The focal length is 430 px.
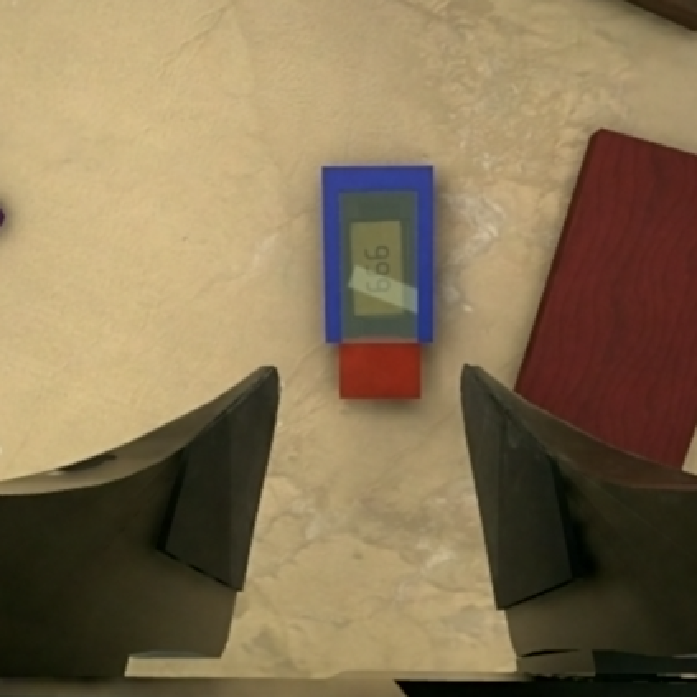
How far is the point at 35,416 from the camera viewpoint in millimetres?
225

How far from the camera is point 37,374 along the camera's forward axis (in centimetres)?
22.2

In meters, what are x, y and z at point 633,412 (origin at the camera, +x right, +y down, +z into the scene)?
(0.132, 0.029, 0.189)

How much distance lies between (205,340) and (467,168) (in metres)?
0.146

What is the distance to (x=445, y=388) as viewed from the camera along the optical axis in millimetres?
206

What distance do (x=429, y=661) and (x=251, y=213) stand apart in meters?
0.241

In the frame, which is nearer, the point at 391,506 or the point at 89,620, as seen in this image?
the point at 89,620

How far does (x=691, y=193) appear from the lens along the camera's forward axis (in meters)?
0.174

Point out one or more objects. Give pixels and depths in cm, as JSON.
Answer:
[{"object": "sleeve", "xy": [379, 274], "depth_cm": 18.0}]

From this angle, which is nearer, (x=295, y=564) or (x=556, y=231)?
(x=556, y=231)

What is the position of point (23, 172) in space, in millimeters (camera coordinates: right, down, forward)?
(-148, -82, 209)

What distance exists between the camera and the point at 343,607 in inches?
8.89

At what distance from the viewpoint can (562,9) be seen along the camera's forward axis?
0.585 feet

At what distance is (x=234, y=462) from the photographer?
10.9 cm

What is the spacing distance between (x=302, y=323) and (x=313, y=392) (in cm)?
3.4

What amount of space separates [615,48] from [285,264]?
0.579ft

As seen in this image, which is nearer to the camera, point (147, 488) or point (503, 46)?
point (147, 488)

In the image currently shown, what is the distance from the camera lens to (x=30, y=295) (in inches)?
8.53
